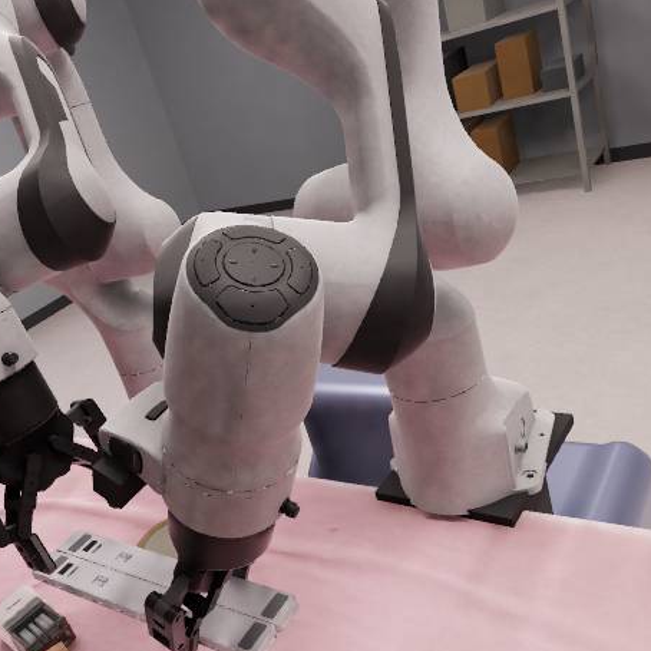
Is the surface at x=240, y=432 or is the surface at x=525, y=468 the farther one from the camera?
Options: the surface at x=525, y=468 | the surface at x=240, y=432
the surface at x=525, y=468
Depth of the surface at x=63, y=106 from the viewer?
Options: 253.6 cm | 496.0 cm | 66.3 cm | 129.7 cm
66.3 cm
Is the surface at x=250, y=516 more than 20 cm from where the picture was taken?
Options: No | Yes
Yes
